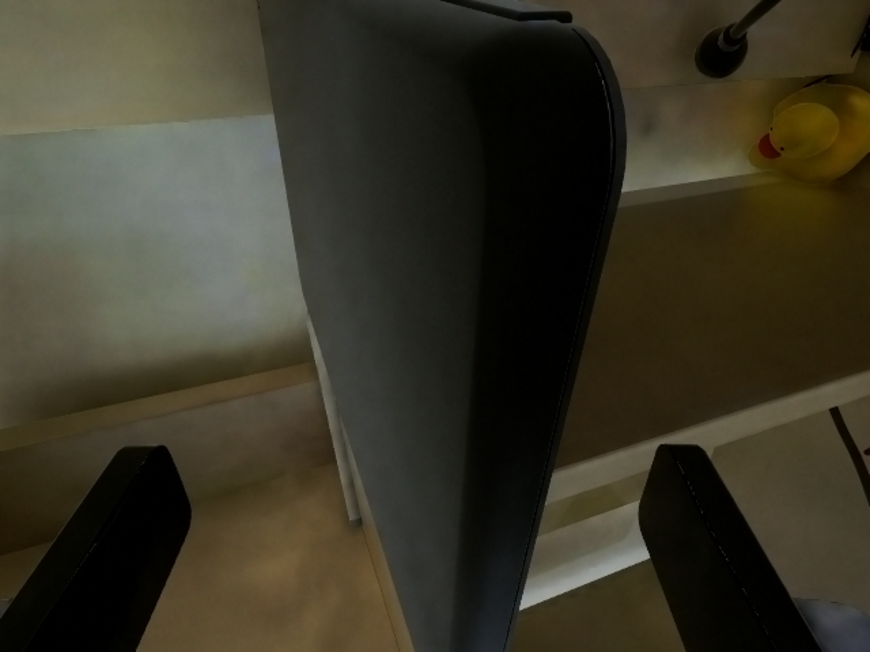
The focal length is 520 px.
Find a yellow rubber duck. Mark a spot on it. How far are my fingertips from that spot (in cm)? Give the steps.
Where the fingertips would meet: at (415, 427), depth ≈ 10.6 cm
Yellow rubber duck: at (805, 143), depth ≈ 41.9 cm
Ahead = object depth - fingertip depth = 41.9 - 10.6 = 31.3 cm
Right of the fingertips ≈ 30.3 cm
Down from the fingertips ≈ -16.8 cm
Straight-line distance = sqrt(ahead^2 + right^2 + down^2) = sqrt(31.3^2 + 30.3^2 + (-16.8)^2) = 46.7 cm
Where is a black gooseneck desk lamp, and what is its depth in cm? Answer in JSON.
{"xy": [732, 49], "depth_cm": 31.7}
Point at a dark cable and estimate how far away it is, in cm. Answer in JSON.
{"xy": [847, 436], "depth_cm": 37.0}
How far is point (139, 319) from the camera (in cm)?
37.9
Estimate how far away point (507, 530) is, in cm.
8.0
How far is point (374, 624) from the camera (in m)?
0.333
